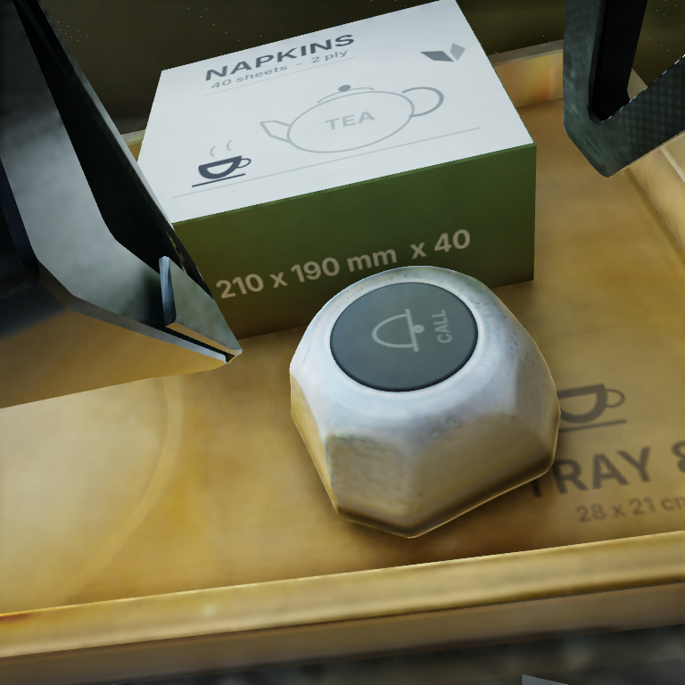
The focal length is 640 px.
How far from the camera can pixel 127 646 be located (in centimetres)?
12.5

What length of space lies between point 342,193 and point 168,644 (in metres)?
0.111

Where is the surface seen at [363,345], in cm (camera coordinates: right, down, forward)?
(0.5, 0.1, 14.2)

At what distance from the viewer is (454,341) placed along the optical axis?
5.46 inches

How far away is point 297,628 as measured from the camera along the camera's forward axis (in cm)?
12.2

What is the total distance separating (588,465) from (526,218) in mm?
68

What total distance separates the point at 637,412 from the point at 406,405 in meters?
0.066

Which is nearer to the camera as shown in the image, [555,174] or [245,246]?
[245,246]

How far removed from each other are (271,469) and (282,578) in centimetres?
3.0

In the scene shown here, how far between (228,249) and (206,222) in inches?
0.41

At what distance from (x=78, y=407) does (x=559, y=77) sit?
0.706 ft

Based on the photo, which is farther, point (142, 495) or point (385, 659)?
point (142, 495)

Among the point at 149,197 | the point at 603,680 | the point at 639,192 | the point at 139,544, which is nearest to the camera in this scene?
the point at 149,197

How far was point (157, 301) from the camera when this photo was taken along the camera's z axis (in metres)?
0.062

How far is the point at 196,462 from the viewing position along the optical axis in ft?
0.573

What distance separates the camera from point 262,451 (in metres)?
0.173

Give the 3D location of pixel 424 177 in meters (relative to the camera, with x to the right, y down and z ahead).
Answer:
(0.021, -0.042, 0.165)

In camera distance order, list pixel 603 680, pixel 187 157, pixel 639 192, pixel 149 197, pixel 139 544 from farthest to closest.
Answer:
pixel 639 192 > pixel 187 157 > pixel 139 544 > pixel 603 680 > pixel 149 197

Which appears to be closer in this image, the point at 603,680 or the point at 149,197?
the point at 149,197

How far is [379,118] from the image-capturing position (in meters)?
0.182

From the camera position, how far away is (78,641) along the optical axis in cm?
12.7

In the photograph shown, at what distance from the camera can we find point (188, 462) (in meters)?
0.175

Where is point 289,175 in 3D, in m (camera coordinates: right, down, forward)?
(-0.014, -0.045, 0.173)
